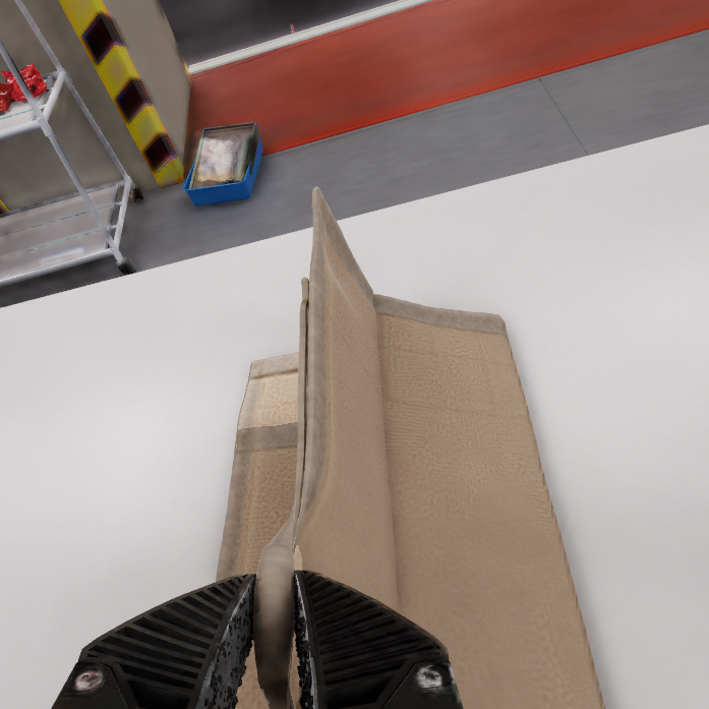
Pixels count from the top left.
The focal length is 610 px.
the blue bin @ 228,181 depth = 1.933 metres.
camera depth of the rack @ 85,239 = 1.854 metres.
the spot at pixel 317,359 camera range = 0.221 metres.
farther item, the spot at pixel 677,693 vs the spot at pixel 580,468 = The spot at pixel 580,468.
